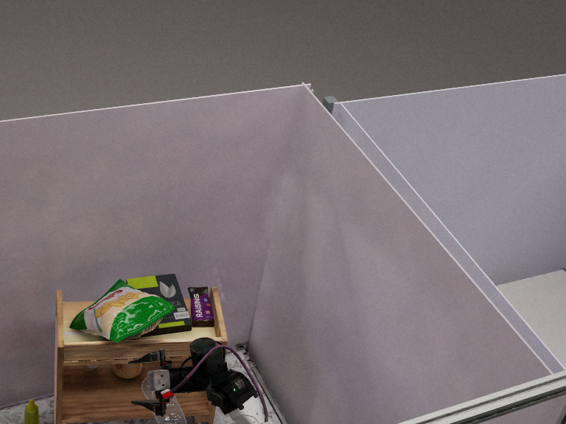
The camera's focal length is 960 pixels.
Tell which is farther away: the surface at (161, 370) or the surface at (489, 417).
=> surface at (161, 370)
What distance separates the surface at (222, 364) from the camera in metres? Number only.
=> 2.12
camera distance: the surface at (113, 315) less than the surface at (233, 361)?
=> Yes
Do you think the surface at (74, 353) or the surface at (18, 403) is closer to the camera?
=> surface at (74, 353)
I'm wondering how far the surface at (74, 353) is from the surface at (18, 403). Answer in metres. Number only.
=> 0.55
